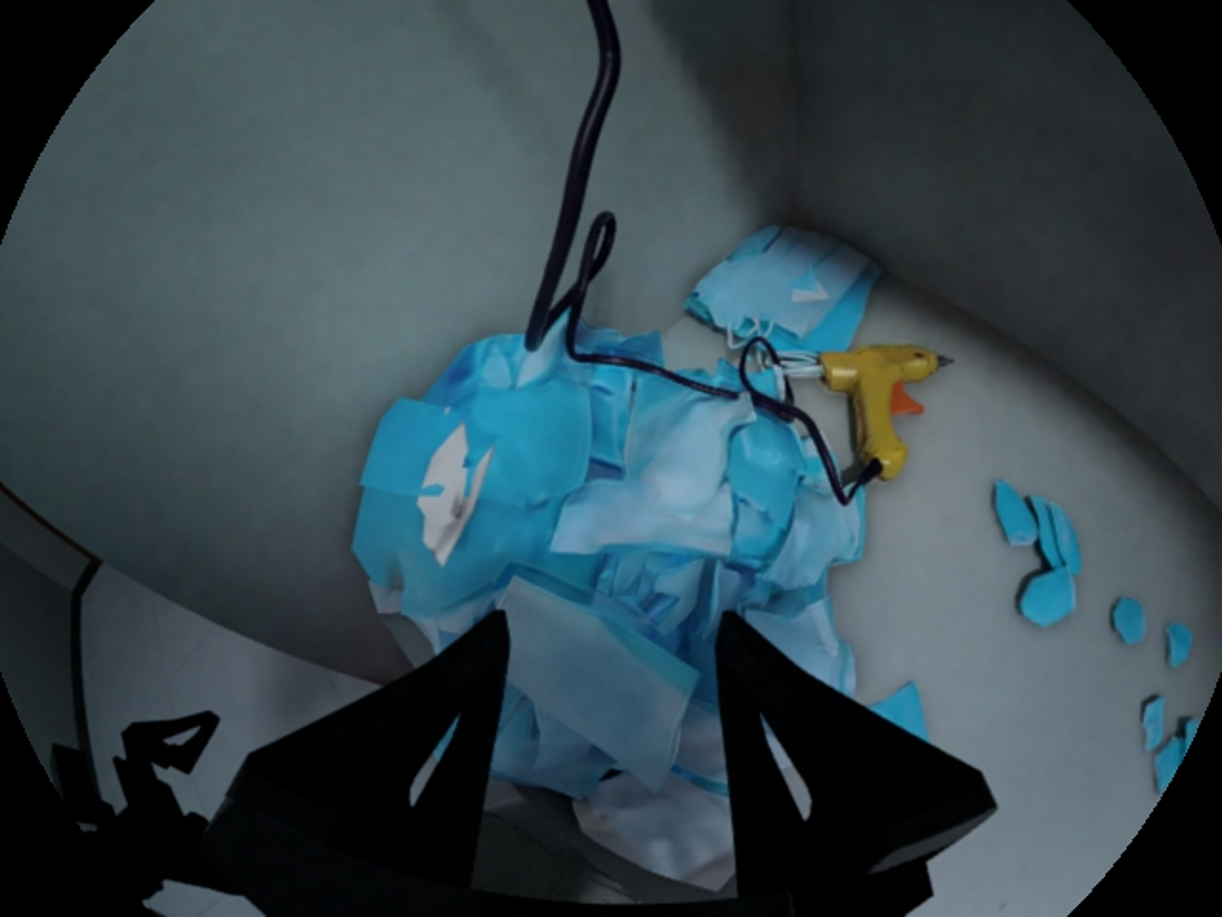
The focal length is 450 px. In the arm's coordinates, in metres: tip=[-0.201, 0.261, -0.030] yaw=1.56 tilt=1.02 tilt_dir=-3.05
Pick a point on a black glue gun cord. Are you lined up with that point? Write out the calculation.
Black glue gun cord: pixel (602, 25)
Where the gripper would land if lowered vertically: (632, 659)
Offset right in the image ~ 0.011 m, after correcting for the viewing angle (in raw pixels, the point is left of the landing spot)
Offset up in the image ~ 0.098 m
Image right, in the arm's axes = (cos(yaw), sin(yaw)) = (cos(1.56), sin(1.56)) = (0.011, 1.000)
Image up, in the arm's axes = (-sin(yaw), cos(yaw)) = (-1.000, 0.011)
Move = offset right * image right + offset up * image up = 0.011 * (0.011, 1.000) + 0.098 * (-1.000, 0.011) = (-0.098, 0.012) m
Goal = tip + move = (-0.201, 0.261) + (-0.098, 0.012) = (-0.299, 0.273) m
Length of the move = sqrt((-0.098)**2 + 0.012**2) = 0.099 m
Lined up (within 0.02 m)? 0.099 >= 0.02, so no
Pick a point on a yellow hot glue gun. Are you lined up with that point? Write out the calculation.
Yellow hot glue gun: pixel (867, 365)
Where the gripper would land if lowered vertically: (632, 659)
Offset right in the image ~ 0.163 m
Offset up in the image ~ 0.195 m
Image right, in the arm's axes = (cos(yaw), sin(yaw)) = (cos(1.56), sin(1.56)) = (0.011, 1.000)
Image up, in the arm's axes = (-sin(yaw), cos(yaw)) = (-1.000, 0.011)
Move = offset right * image right + offset up * image up = 0.163 * (0.011, 1.000) + 0.195 * (-1.000, 0.011) = (-0.193, 0.165) m
Goal = tip + move = (-0.201, 0.261) + (-0.193, 0.165) = (-0.394, 0.426) m
Length of the move = sqrt((-0.193)**2 + 0.165**2) = 0.254 m
Lined up (within 0.02 m)? 0.254 >= 0.02, so no
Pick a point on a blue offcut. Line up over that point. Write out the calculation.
Blue offcut: pixel (545, 415)
Where the gripper would land if lowered vertically: (632, 659)
Offset right in the image ~ -0.034 m
Offset up in the image ~ 0.090 m
Image right, in the arm's axes = (cos(yaw), sin(yaw)) = (cos(1.56), sin(1.56)) = (0.011, 1.000)
Image up, in the arm's axes = (-sin(yaw), cos(yaw)) = (-1.000, 0.011)
Move = offset right * image right + offset up * image up = -0.034 * (0.011, 1.000) + 0.090 * (-1.000, 0.011) = (-0.090, -0.033) m
Goal = tip + move = (-0.201, 0.261) + (-0.090, -0.033) = (-0.291, 0.228) m
Length of the move = sqrt((-0.090)**2 + (-0.033)**2) = 0.096 m
Already lined up (within 0.02 m)? 0.096 >= 0.02, so no
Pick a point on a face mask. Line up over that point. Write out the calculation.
Face mask: pixel (730, 295)
Where the gripper would land if lowered vertically: (632, 659)
Offset right in the image ~ 0.073 m
Offset up in the image ~ 0.281 m
Image right, in the arm's axes = (cos(yaw), sin(yaw)) = (cos(1.56), sin(1.56)) = (0.011, 1.000)
Image up, in the arm's axes = (-sin(yaw), cos(yaw)) = (-1.000, 0.011)
Move = offset right * image right + offset up * image up = 0.073 * (0.011, 1.000) + 0.281 * (-1.000, 0.011) = (-0.280, 0.076) m
Goal = tip + move = (-0.201, 0.261) + (-0.280, 0.076) = (-0.481, 0.337) m
Length of the move = sqrt((-0.280)**2 + 0.076**2) = 0.290 m
Already lined up (within 0.02 m)? 0.290 >= 0.02, so no
